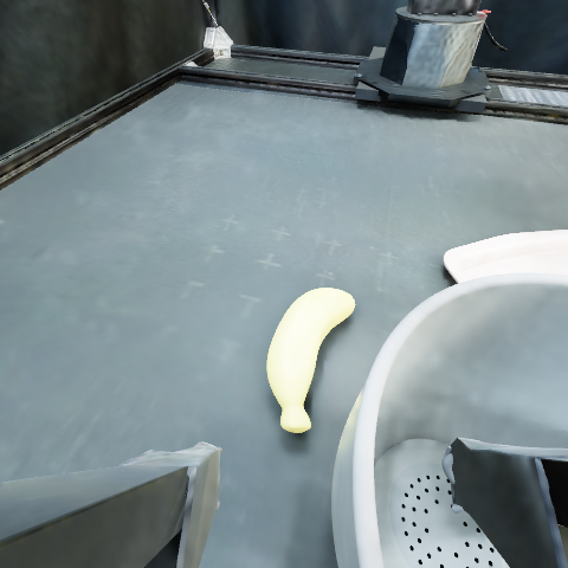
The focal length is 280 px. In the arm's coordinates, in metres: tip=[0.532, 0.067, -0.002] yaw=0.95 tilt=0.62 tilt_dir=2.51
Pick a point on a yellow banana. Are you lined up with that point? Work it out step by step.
Yellow banana: at (285, 353)
Where the gripper would land if lowered straight down: (307, 483)
Gap right in the picture ≈ -0.012 m
Gap up in the picture ≈ 0.056 m
Picture right, in the arm's axes = (cos(yaw), sin(yaw)) = (cos(0.95), sin(0.95)) = (0.582, 0.813)
Picture up, in the arm's axes = (-sin(yaw), cos(yaw)) = (-0.813, 0.582)
Move = gap right × picture right + gap up × picture up = -0.012 × (0.582, 0.813) + 0.056 × (-0.813, 0.582) = (-0.053, 0.023) m
Goal = tip + move = (0.532, 0.067) + (-0.053, 0.023) = (0.479, 0.090) m
Length of the move = √((-0.053)² + 0.023²) = 0.058 m
Lined up (within 0.02 m)? 0.058 ≥ 0.02, so no
